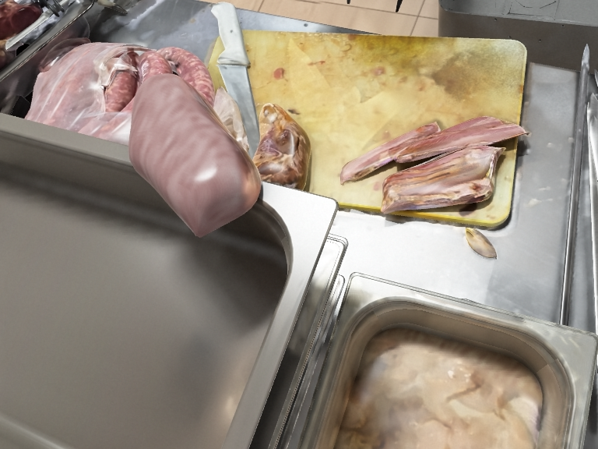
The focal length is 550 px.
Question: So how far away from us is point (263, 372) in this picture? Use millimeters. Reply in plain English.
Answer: Estimated at 414 mm.

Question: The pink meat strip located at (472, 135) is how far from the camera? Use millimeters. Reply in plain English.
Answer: It's roughly 734 mm from the lens.

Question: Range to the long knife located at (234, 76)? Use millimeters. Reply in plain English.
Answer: I'd say 867 mm.

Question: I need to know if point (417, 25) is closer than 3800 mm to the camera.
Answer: yes

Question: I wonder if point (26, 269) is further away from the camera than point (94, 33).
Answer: no

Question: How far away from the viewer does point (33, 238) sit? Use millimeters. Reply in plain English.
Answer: 625 mm from the camera.

